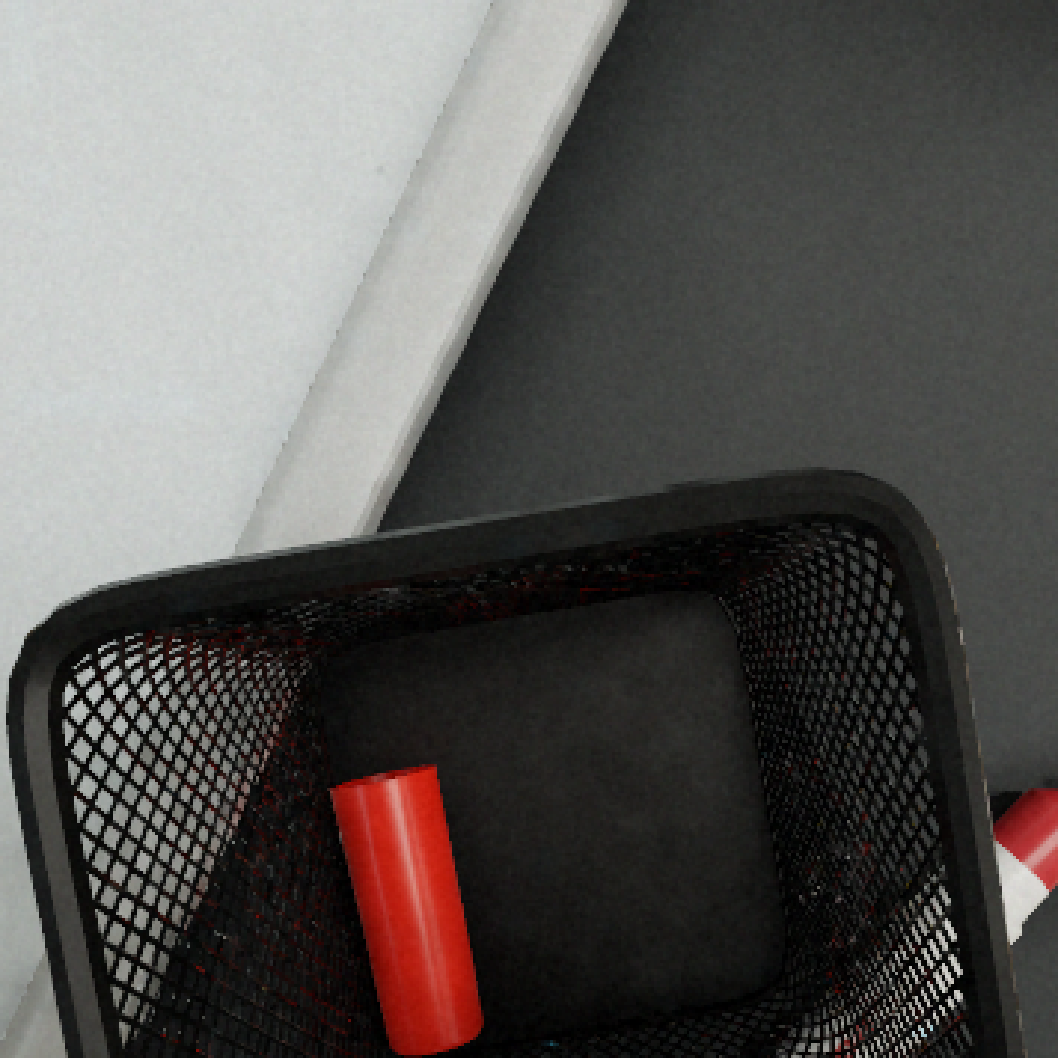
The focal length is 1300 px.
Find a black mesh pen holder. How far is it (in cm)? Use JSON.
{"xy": [589, 744], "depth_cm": 21.6}
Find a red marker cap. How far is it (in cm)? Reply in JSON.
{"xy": [411, 964], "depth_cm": 20.0}
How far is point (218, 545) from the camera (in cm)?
20.4
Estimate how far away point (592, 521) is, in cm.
11.0
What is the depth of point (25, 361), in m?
0.200
